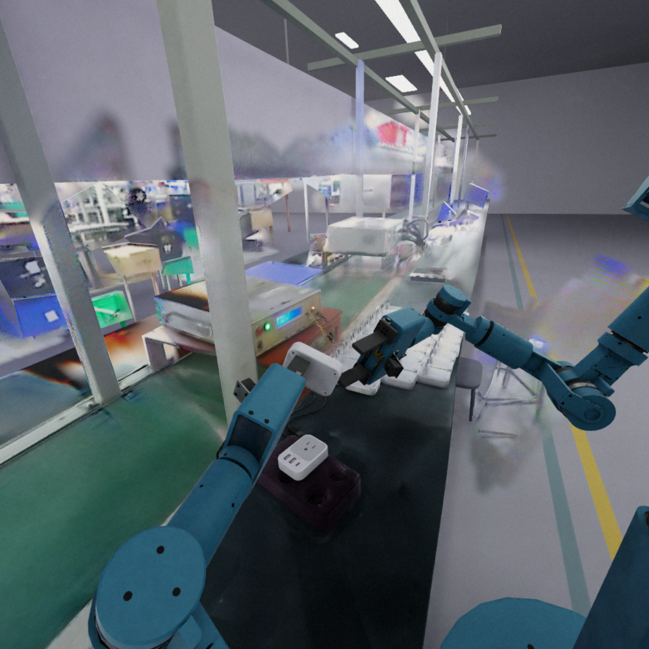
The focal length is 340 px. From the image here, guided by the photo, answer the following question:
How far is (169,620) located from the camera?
18.3 centimetres

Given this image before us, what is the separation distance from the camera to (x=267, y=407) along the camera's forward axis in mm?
338

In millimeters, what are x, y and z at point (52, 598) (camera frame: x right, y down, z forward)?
(-380, 384, 475)

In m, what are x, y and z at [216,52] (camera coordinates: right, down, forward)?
(-0.150, -0.381, 0.475)

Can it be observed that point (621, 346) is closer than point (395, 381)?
Yes

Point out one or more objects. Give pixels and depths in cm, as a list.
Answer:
- grey upright post (220,230): 53.5 cm
- white adapter (298,466): 58.6 cm

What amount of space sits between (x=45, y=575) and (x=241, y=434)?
1.481ft

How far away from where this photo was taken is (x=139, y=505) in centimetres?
60.7

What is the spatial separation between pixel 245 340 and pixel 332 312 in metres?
0.494

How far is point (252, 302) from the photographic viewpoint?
3.019ft

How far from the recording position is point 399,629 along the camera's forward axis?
0.421m

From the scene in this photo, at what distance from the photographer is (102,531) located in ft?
1.854

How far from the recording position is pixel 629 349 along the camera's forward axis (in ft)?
1.933

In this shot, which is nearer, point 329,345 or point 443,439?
point 443,439

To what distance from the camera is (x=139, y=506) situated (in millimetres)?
606

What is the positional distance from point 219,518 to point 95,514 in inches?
18.20

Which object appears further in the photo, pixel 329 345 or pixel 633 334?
pixel 329 345

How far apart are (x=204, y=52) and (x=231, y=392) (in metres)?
0.532
